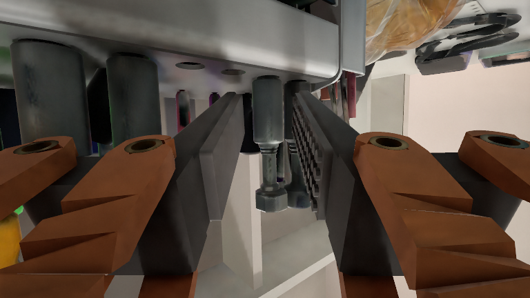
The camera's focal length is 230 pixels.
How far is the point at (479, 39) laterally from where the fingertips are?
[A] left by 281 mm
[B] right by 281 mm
B

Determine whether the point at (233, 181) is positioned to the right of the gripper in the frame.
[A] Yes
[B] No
B

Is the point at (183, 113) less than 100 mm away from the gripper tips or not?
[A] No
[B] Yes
B

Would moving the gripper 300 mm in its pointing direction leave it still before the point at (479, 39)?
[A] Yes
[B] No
B

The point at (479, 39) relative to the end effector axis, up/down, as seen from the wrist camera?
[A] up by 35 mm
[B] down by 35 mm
A

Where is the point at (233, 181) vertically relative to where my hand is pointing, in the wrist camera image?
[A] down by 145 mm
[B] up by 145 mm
A

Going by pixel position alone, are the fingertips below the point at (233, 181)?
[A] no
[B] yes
A

